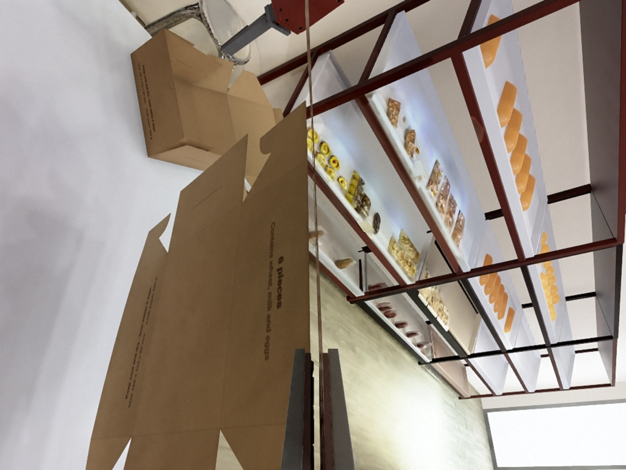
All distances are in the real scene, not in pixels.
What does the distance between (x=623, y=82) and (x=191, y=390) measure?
1852mm

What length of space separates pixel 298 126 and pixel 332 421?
230 millimetres

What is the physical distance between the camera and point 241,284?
0.287 m

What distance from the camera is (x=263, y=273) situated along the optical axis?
272 mm

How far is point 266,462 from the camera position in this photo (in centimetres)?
21.6

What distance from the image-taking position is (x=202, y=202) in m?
0.386

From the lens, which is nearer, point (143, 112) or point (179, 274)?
point (179, 274)

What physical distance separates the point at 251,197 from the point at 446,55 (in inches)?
54.34

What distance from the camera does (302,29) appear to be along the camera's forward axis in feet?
1.688

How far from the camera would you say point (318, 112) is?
5.486 feet

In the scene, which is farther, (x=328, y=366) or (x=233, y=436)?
(x=233, y=436)

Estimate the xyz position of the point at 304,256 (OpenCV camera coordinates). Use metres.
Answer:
(-0.005, 0.013, 0.249)

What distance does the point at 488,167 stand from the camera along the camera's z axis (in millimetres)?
1892

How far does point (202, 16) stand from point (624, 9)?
138.9 centimetres

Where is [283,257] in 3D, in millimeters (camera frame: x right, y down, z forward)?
(-19, 14, 263)

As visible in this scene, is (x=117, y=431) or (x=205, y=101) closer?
(x=117, y=431)

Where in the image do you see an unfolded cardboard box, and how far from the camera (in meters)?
(167, 380), 0.315 meters

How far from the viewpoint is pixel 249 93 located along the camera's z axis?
2.683 ft
